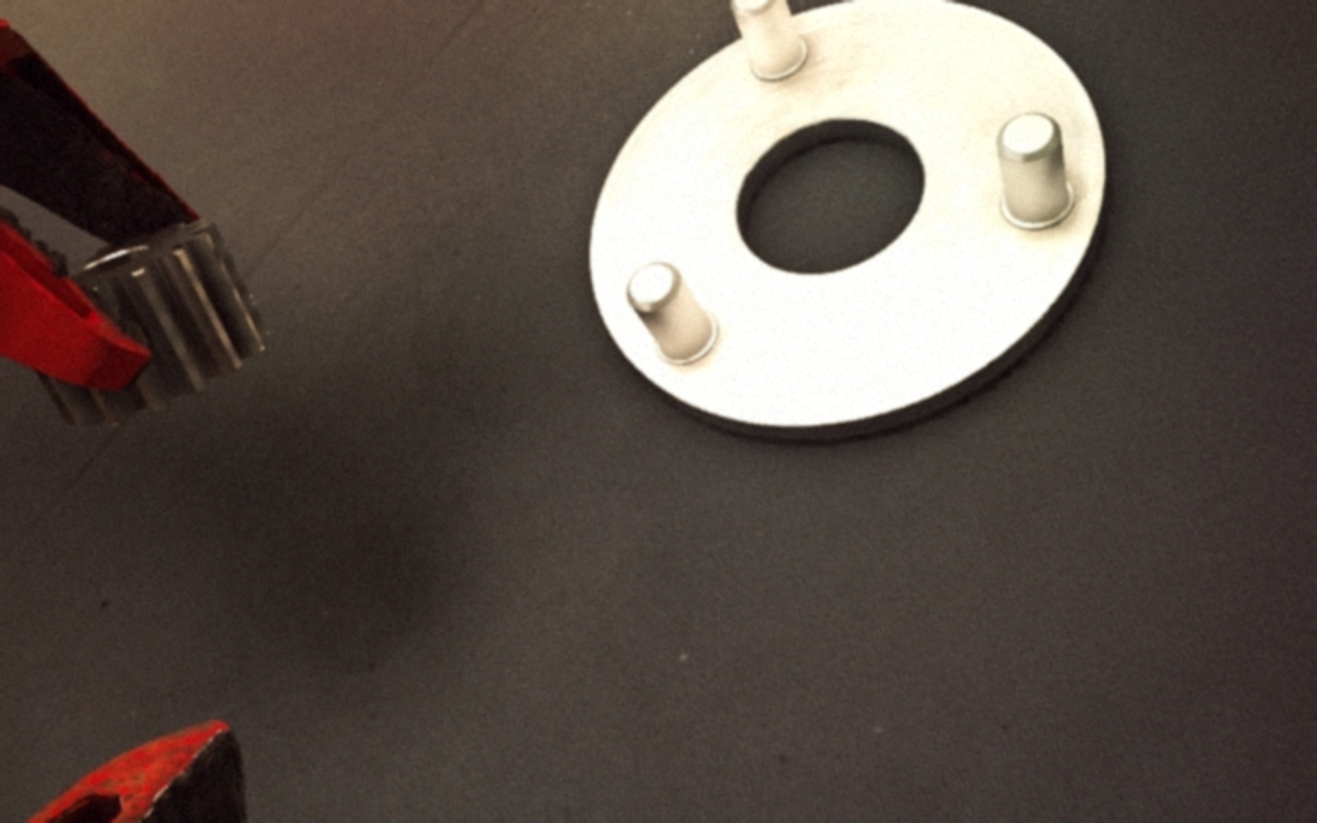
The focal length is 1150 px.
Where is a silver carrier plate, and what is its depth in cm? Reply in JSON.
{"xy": [671, 271], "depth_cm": 27.9}
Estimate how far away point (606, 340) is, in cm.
32.0
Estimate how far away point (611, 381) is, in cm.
31.2
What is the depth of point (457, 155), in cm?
37.7
